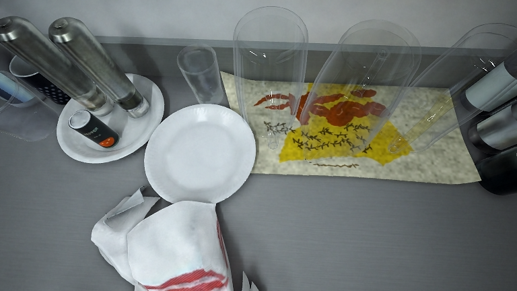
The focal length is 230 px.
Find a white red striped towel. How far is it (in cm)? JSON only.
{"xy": [194, 242], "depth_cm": 35.9}
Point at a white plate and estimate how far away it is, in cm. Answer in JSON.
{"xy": [210, 135], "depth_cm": 48.7}
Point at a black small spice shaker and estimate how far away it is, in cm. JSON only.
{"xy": [85, 124], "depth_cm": 40.2}
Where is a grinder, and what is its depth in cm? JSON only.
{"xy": [60, 34], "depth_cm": 31.6}
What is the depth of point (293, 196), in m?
0.434
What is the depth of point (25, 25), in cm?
33.2
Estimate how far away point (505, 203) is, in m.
0.420
